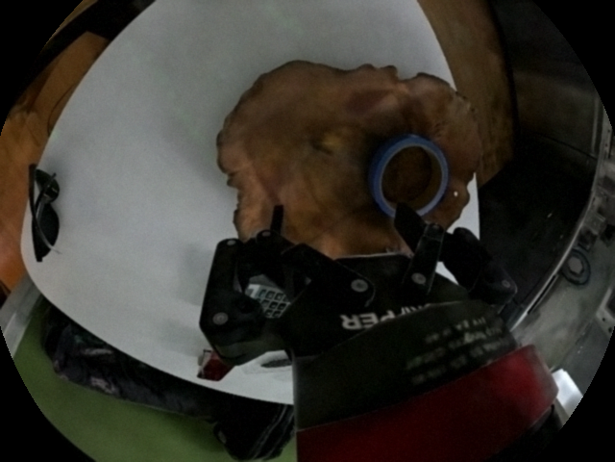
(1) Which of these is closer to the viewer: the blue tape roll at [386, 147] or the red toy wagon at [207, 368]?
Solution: the blue tape roll
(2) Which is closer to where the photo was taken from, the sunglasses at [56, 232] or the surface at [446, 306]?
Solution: the surface at [446, 306]
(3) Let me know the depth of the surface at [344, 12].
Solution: 147 millimetres
